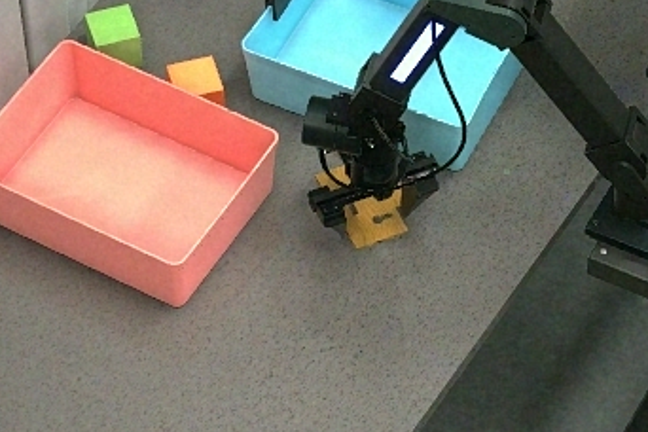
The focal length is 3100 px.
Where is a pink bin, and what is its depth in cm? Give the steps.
Location: (177, 198)
Endpoints: (0, 113), (244, 228)
Size in pixels = sqrt((244 - 0)**2 + (228 - 113)**2) = 270 px
Physical size ~ 34.7 cm
Distance = focal length * physical size / size in pixels = 3100 * 34.7 / 270 = 398.4 cm
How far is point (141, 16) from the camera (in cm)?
418.1
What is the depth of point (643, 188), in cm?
368.5
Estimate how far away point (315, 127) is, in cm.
377.3
